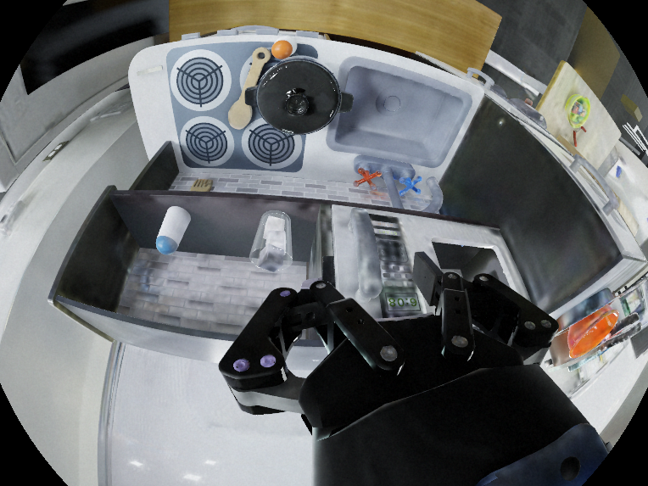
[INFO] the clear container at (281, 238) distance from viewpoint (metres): 0.26
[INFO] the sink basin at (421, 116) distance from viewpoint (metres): 0.45
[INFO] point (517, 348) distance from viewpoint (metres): 0.07
